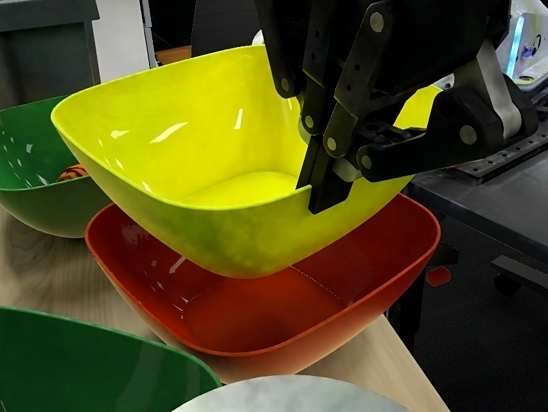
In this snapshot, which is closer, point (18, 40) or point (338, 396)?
point (338, 396)

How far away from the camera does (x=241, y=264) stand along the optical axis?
278 mm

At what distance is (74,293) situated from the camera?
461 mm

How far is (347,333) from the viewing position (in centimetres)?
32.9

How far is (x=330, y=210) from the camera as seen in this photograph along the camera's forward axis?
0.273 m

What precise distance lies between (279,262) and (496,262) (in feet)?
5.198

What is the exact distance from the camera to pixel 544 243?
518 millimetres

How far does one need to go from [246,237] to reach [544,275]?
1.608 m

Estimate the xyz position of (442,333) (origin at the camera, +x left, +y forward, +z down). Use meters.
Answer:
(-0.472, 1.622, 0.358)

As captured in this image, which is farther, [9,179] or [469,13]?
[9,179]

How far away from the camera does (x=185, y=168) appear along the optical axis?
0.410 metres

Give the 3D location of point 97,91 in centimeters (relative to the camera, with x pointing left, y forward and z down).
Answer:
(11.4, 37.4, -7.4)

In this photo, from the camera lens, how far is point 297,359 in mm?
310

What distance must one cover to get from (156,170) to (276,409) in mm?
258

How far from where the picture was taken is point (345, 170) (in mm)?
234

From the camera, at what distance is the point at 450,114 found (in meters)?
0.178

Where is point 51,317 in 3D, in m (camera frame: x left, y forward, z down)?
(0.120, 0.312, 0.060)

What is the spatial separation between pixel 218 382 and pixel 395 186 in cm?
13.6

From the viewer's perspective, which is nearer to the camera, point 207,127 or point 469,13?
point 469,13

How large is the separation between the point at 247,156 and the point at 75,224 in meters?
0.166

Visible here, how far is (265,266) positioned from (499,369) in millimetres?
1407

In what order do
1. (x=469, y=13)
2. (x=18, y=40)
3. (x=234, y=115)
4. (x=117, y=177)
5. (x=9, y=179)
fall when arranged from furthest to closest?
1. (x=18, y=40)
2. (x=9, y=179)
3. (x=234, y=115)
4. (x=117, y=177)
5. (x=469, y=13)

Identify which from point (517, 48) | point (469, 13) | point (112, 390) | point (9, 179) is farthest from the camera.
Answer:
point (517, 48)
